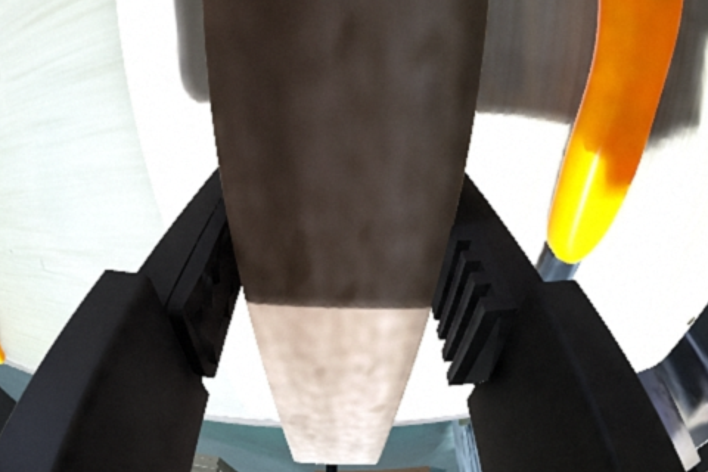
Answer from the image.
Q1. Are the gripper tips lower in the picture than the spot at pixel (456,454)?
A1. No.

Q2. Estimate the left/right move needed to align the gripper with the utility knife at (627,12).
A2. 78 millimetres right.

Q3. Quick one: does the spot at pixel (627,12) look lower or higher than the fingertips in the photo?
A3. Higher.

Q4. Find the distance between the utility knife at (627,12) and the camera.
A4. 61 millimetres.

